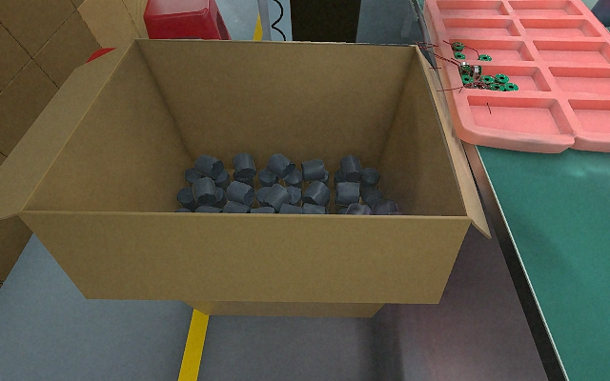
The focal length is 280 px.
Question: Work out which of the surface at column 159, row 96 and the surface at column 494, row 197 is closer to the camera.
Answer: the surface at column 494, row 197

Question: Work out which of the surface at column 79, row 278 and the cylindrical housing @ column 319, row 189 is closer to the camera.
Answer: the surface at column 79, row 278

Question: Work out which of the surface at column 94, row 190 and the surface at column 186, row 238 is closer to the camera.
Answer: the surface at column 186, row 238

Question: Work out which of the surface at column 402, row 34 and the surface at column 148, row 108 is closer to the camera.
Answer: the surface at column 148, row 108

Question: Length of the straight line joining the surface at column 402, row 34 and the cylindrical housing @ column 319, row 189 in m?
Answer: roughly 1.652 m

